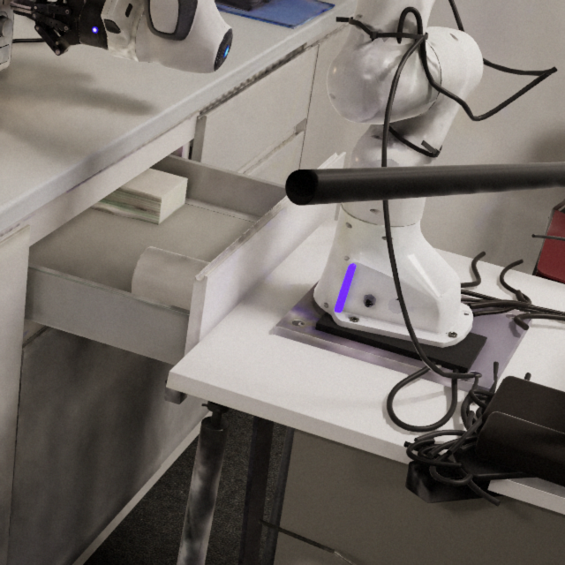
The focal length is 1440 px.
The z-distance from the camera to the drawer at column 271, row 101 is 2.76 metres.
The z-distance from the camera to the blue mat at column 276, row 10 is 2.91 metres.
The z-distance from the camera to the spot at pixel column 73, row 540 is 2.38 metres.
